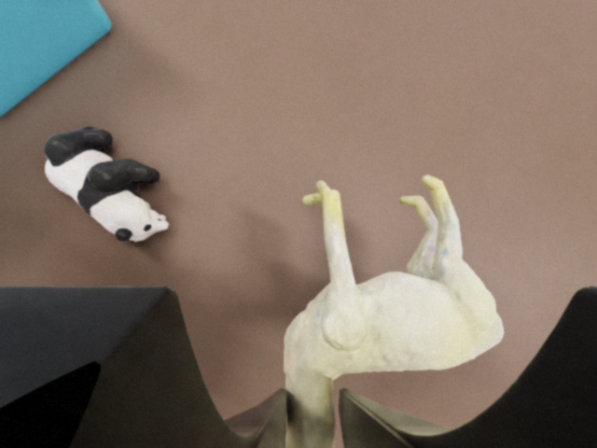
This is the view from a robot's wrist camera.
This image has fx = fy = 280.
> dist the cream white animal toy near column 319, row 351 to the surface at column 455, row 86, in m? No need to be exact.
Somewhere around 0.25 metres.
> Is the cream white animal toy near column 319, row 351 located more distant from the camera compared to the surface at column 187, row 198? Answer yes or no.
no
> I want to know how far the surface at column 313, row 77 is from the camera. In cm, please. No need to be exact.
Approximately 24 centimetres.
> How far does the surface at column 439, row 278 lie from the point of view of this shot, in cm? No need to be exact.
The camera is 12 centimetres from the surface at column 439, row 278.
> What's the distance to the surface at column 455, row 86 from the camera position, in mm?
Roughly 237 millimetres.
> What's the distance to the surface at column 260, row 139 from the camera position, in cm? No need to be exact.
The depth is 23 centimetres.
